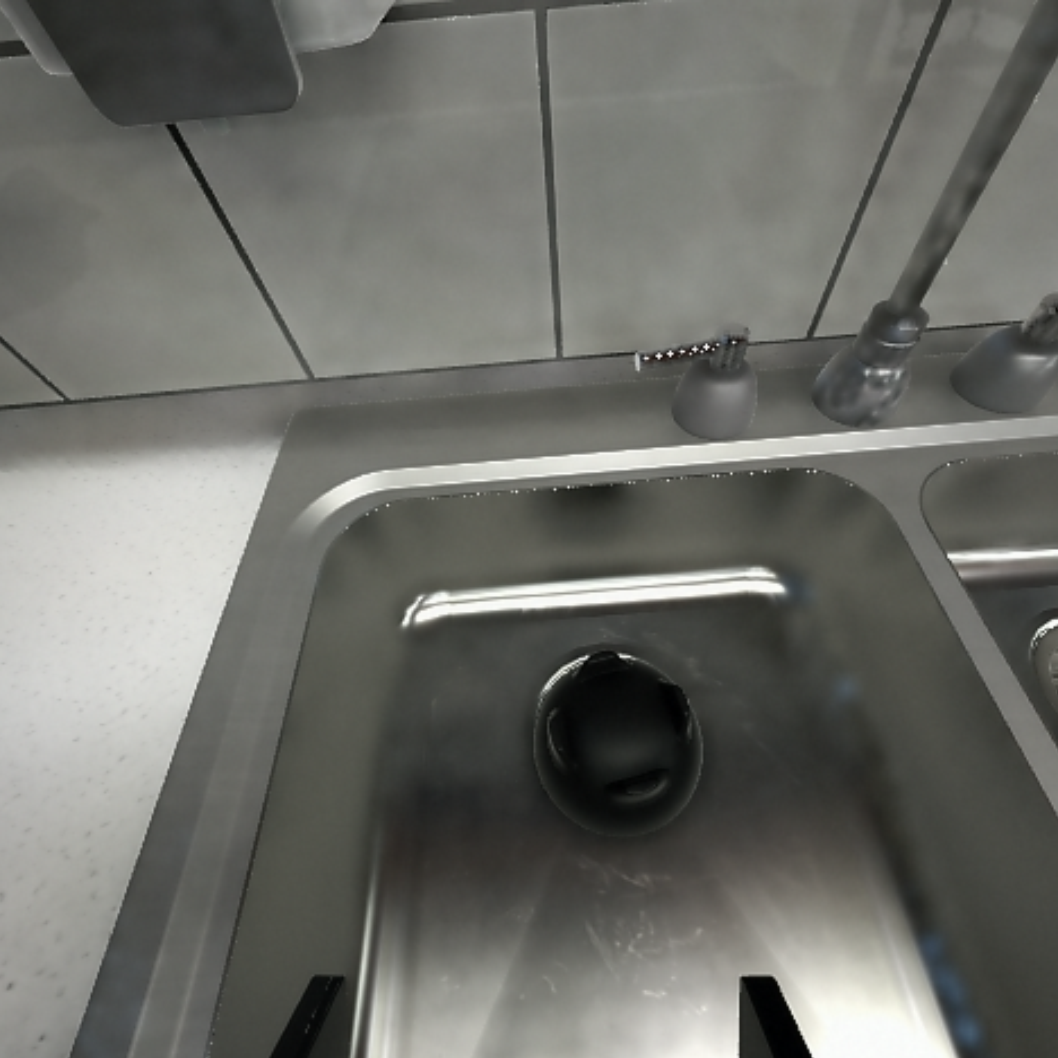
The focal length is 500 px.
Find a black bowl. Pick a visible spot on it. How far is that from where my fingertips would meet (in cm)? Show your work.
Where the fingertips would meet: pixel (545, 959), depth: about 12.1 cm
Black bowl: pixel (595, 722), depth: about 31.8 cm
Forward = object depth - fingertip depth = 31.8 - 12.1 = 19.7 cm
Right of the fingertips: about 2.8 cm
Down from the fingertips: about 1.3 cm
Straight-line distance = sqrt(forward^2 + right^2 + down^2) = sqrt(19.7^2 + 2.8^2 + 1.3^2) = 19.9 cm
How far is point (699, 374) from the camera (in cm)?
32.4
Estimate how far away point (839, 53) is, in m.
0.261
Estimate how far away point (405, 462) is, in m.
0.346
